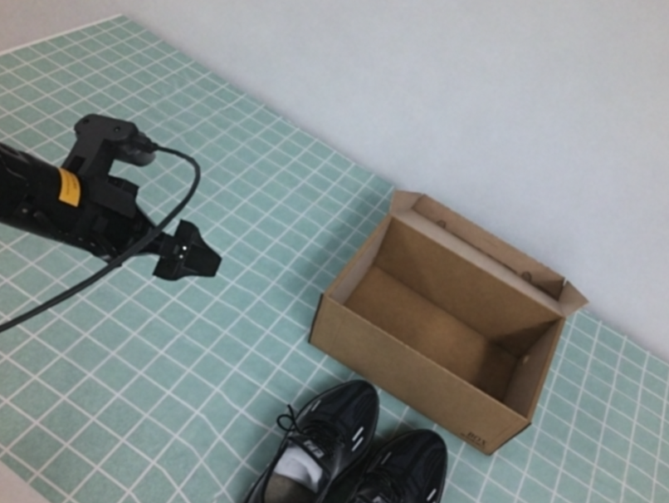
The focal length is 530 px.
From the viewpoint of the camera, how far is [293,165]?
42.38 inches

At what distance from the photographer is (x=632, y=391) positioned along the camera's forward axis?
2.953 feet

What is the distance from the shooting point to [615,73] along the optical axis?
0.772m

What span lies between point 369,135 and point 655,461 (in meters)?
0.775

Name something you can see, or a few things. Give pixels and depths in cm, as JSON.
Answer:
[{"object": "brown cardboard shoe box", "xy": [438, 340], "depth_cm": 87.3}]

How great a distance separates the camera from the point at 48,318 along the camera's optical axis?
752mm

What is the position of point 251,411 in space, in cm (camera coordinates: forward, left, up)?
(72.9, 11.3, -21.8)

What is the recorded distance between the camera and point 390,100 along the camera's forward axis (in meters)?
1.019

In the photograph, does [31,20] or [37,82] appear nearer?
[37,82]

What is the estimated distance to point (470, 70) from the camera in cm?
89.7

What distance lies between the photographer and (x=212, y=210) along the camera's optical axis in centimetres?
94.6

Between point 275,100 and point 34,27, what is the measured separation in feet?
2.772

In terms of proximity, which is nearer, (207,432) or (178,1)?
(207,432)

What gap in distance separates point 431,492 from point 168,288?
1.567 ft

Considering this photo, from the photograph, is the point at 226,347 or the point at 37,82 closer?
the point at 226,347

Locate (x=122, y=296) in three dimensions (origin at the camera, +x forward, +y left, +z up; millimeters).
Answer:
(799, 310, -66)

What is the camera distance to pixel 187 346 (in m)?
0.770

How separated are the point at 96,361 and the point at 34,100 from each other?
22.48 inches
